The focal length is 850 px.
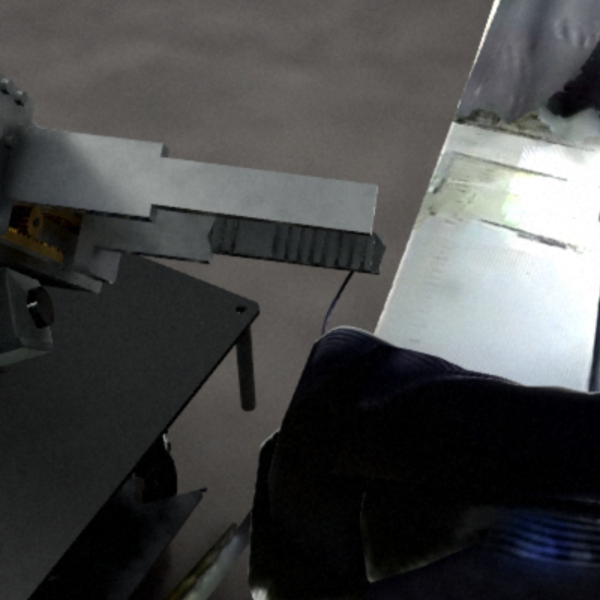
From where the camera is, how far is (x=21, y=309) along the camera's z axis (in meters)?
0.241

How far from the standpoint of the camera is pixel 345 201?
20.8 centimetres

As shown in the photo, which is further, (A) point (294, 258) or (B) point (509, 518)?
(B) point (509, 518)

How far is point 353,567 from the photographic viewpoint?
0.302 meters

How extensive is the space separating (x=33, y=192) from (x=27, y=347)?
4.9cm

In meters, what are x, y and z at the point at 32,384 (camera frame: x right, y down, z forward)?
(-0.289, 0.090, 0.927)

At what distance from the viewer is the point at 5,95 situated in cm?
21.0

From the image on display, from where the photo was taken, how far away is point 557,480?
0.988ft

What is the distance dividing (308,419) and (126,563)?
2.409ft

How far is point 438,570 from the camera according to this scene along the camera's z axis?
295 mm

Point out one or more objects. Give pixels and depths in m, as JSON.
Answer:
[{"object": "black folded fabric", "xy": [581, 459], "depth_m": 0.307}]

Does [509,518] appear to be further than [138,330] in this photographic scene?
No

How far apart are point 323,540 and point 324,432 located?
3.7 centimetres

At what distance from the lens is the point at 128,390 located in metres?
0.920

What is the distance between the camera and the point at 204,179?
0.695 feet

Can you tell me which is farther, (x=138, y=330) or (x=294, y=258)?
(x=138, y=330)

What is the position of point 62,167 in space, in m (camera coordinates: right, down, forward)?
(-0.061, -0.034, 0.215)

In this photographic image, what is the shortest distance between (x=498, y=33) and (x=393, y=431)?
0.417m
